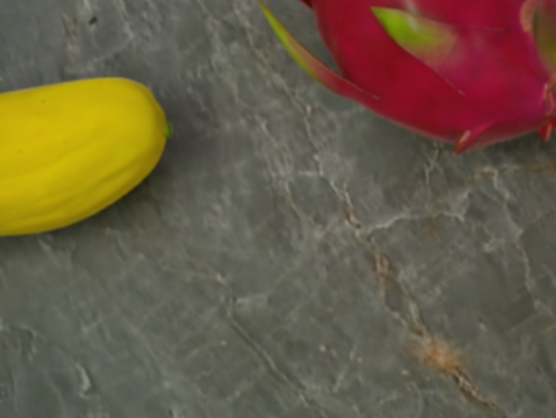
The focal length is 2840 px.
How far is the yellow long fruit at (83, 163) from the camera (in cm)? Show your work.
Physical span ≈ 5.3 cm
Edges: (73, 81), (90, 214)
Span in the image = √((90 − 73)² + (214 − 81)²) = 134 px
Distance = focal length × physical span ÷ span in the image = 2840 × 5.3 ÷ 134 = 112.3 cm
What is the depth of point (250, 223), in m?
1.163
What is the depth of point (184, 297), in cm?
114.7
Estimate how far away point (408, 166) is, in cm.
117.9
